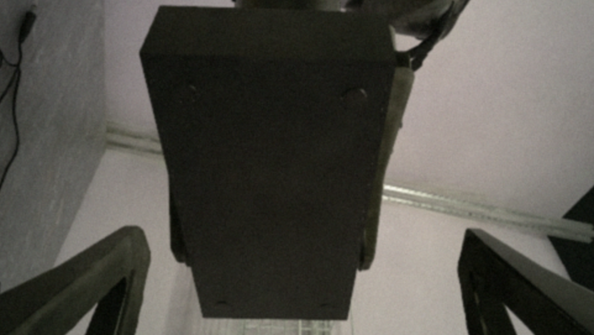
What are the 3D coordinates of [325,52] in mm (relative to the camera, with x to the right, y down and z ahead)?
(8, -30, 129)

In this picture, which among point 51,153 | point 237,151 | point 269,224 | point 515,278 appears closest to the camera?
point 515,278

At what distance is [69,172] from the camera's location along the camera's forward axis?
663 mm

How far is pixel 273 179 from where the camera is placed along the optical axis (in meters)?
0.160

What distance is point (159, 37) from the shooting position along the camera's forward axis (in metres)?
0.133

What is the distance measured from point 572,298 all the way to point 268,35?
9.6 centimetres

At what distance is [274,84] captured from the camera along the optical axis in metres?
0.133

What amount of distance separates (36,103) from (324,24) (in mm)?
448

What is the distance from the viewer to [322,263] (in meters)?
0.194

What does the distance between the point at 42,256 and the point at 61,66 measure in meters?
0.239

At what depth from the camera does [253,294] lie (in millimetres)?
211

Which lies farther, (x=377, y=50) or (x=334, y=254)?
(x=334, y=254)

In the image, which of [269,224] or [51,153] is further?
[51,153]

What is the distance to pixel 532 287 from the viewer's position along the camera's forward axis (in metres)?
0.099

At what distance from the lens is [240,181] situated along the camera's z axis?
16.1 centimetres

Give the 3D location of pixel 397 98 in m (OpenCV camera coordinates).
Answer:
(0.041, -0.028, 0.201)

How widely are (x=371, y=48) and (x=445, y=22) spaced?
0.573 ft

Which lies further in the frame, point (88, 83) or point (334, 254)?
point (88, 83)

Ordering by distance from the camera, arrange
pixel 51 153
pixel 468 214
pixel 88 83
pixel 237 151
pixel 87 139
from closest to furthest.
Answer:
pixel 237 151
pixel 51 153
pixel 88 83
pixel 87 139
pixel 468 214

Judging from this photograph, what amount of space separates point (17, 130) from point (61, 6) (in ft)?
0.469

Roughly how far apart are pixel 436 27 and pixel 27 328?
262 mm

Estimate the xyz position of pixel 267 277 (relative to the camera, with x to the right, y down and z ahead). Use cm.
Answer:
(-1.2, 4.5, 20.2)

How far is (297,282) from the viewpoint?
0.204m
